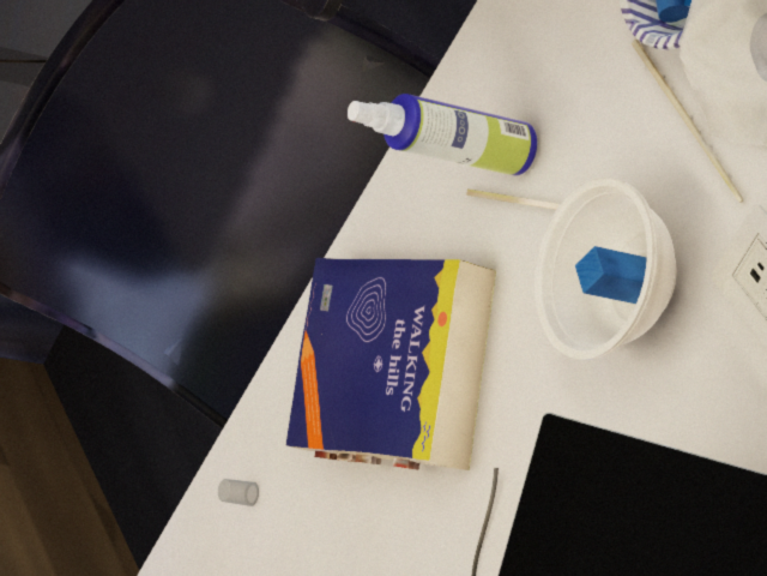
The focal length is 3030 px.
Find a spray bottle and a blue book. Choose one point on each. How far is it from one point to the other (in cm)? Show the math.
Spray bottle: at (495, 150), depth ~ 271.0 cm
Blue book: at (405, 388), depth ~ 276.9 cm
Offset across the image ~ 22.9 cm
Depth offset = 276.9 - 271.0 = 5.9 cm
Distance = sqrt(offset across the image**2 + depth offset**2) = sqrt(22.9**2 + 5.9**2) = 23.6 cm
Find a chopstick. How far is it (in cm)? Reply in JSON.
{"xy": [470, 192], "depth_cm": 280.4}
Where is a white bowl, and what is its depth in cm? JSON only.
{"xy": [590, 335], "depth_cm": 258.4}
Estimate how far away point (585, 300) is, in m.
2.61
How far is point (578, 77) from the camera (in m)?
2.71
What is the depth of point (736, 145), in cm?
251.4
